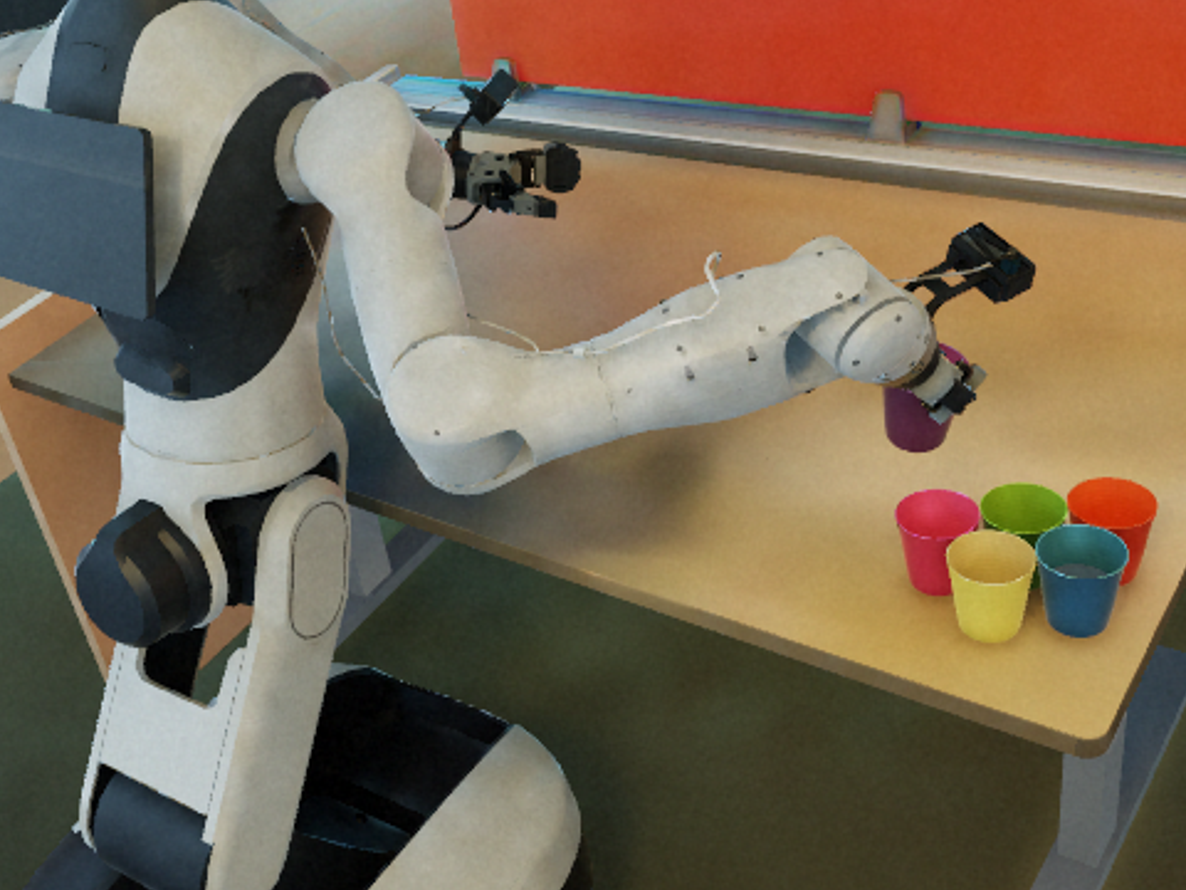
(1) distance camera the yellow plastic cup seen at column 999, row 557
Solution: about 1.44 m
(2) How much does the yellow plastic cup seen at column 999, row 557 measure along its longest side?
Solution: about 0.10 m
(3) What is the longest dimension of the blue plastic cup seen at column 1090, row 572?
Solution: about 0.10 m
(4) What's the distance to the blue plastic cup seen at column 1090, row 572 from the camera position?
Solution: about 1.42 m
